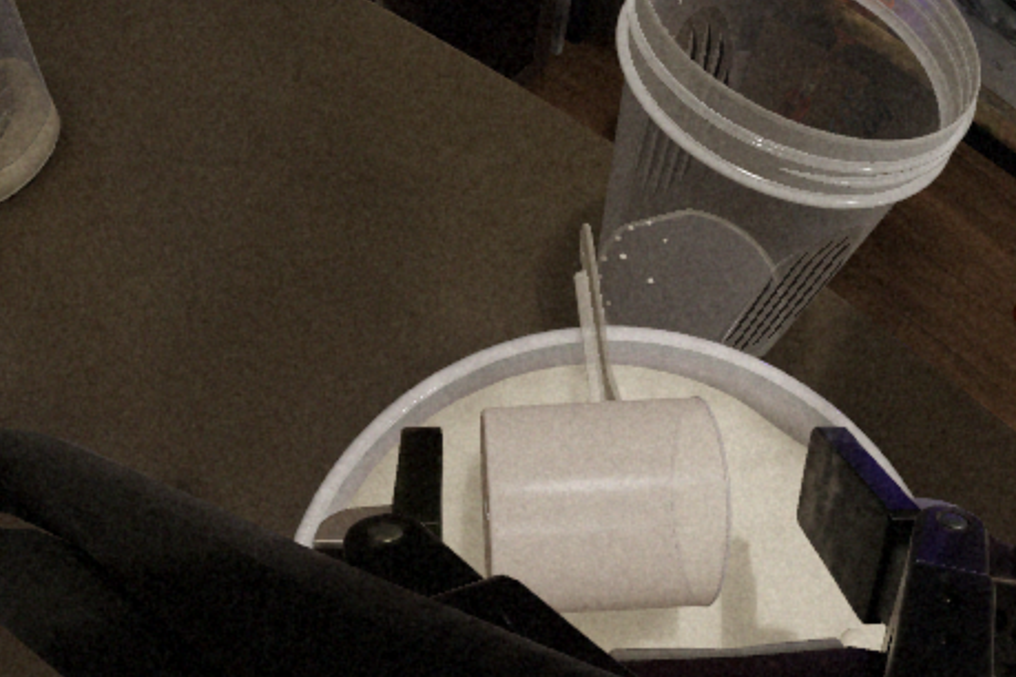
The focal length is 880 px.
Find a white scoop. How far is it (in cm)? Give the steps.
Pixel: (583, 490)
Edge pixels: (480, 422), (712, 412)
Size in the image = √((712 − 480)² + (422 − 412)²) = 232 px
True size ≈ 4.7 cm
Distance from the camera = focal length × true size ÷ size in the image = 880 × 4.7 ÷ 232 = 17.8 cm
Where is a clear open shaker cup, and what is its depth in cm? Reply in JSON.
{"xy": [877, 78], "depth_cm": 23.1}
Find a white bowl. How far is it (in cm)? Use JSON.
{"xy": [339, 498], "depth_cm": 20.1}
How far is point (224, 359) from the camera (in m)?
0.282
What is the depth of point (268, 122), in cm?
32.2
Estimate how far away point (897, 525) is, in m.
0.133
